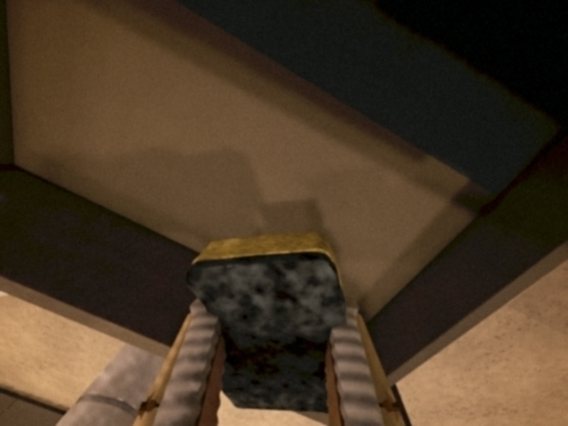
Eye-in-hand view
1. What distance separates the spot at pixel column 273, row 375 from the camera?
(A) 10.6 cm (B) 20.8 cm (C) 5.4 cm
A
2. How much distance separates the camera from the spot at pixel column 306, row 57?
(A) 17.3 cm (B) 30.0 cm
A
3. Estimate how far from the lens the spot at pixel column 269, row 294 is.
(A) 8.4 cm (B) 4.4 cm
A
4. What is the true 3D distance from the spot at pixel column 337, row 62 to the spot at pixel column 269, row 294?
(A) 30.3 cm (B) 20.4 cm
B
5. Where along the depth axis is the spot at pixel column 337, row 62, counting from the camera?
(A) 36.7 cm (B) 53.6 cm (C) 17.2 cm (D) 25.2 cm
C
